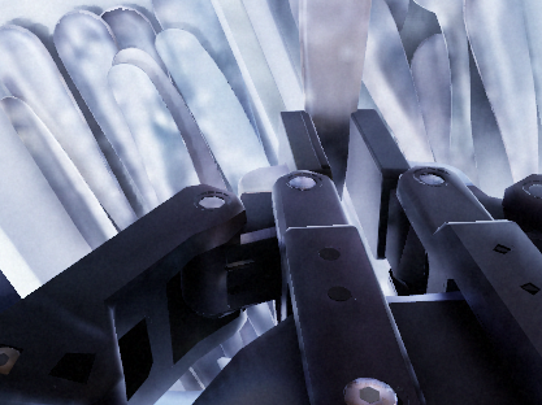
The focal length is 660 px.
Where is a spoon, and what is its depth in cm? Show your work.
Pixel: (498, 68)
Endpoints: (482, 80), (531, 71)
Size in pixels = sqrt((531 - 482)^2 + (80 - 71)^2) = 50 px
Physical size ≈ 1.7 cm
Distance = focal length * physical size / size in pixels = 660 * 1.7 / 50 = 22.4 cm
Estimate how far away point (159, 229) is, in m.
0.110
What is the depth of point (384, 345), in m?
0.077
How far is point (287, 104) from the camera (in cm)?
19.0
